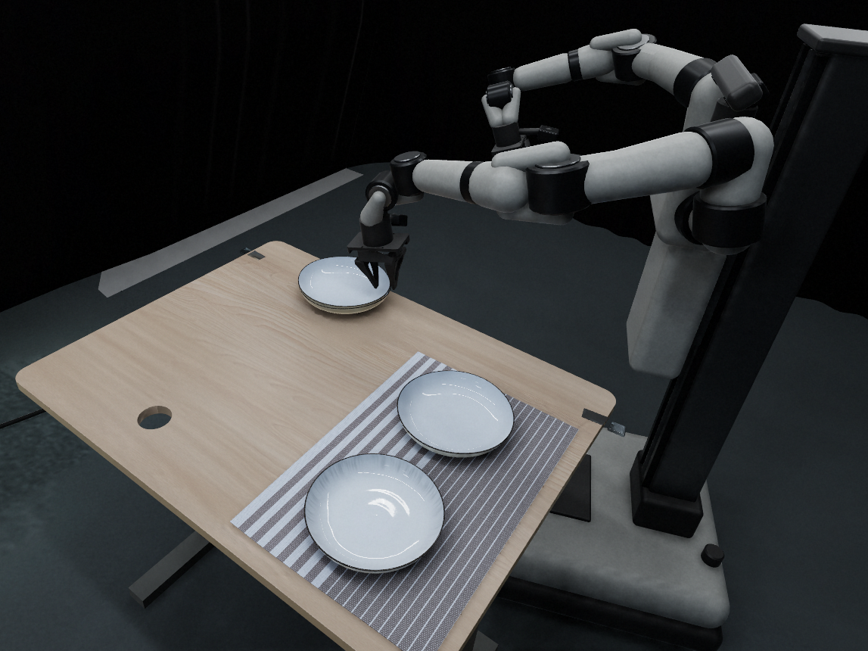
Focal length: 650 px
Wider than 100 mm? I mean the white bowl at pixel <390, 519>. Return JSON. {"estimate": true}
